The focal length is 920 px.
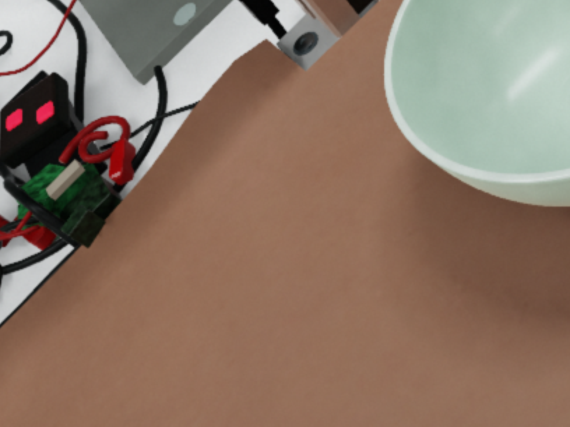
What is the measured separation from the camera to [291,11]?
1.606ft

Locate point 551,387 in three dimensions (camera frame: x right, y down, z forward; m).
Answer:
(0.086, 0.056, 0.295)

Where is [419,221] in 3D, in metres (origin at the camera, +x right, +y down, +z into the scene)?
(0.053, 0.003, 0.360)

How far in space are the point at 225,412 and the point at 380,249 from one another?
89 millimetres

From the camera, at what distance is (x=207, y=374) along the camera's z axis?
1.261ft

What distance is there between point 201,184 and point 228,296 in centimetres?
6.8

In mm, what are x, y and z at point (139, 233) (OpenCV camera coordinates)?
(-71, 10, 455)

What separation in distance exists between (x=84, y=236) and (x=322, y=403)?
179 mm

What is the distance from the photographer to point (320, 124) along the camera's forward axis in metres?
0.417

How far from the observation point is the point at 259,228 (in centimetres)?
41.0

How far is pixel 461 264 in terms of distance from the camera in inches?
13.33

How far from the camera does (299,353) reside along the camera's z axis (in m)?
0.362

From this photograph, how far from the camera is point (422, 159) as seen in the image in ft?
1.232

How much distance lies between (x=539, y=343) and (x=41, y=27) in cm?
45.7

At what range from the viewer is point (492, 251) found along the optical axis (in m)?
0.334

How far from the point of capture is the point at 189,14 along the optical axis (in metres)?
0.527
